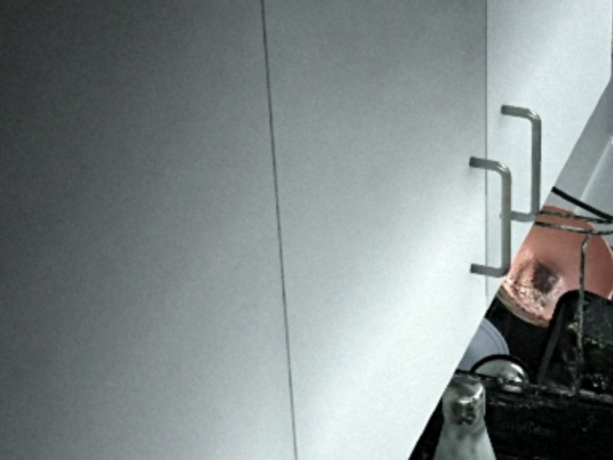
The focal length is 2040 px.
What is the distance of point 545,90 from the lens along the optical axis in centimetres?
175.8

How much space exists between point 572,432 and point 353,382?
2.423 ft

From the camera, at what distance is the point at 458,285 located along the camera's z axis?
1.607 metres

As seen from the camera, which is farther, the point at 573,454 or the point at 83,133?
the point at 573,454

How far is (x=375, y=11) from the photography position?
4.268 feet

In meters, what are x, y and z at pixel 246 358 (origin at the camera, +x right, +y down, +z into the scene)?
(-0.035, 0.075, 1.194)

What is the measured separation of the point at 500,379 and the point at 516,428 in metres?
0.063

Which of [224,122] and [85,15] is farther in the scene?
[224,122]

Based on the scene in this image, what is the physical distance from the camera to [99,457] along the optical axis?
1025 mm

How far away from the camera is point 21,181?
2.938 ft

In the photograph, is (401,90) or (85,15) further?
(401,90)

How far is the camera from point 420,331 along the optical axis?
1.529 metres

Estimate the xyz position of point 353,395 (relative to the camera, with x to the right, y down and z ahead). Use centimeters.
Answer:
(3.2, 11.4, 140.1)

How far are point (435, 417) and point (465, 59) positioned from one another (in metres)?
0.712

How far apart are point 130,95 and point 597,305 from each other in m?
1.131

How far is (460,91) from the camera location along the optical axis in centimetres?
151.4

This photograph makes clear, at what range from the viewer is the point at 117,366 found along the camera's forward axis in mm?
1025

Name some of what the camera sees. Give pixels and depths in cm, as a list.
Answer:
- black dish rack (610,432): 206.8 cm
- cupboards (382,339): 144.1 cm
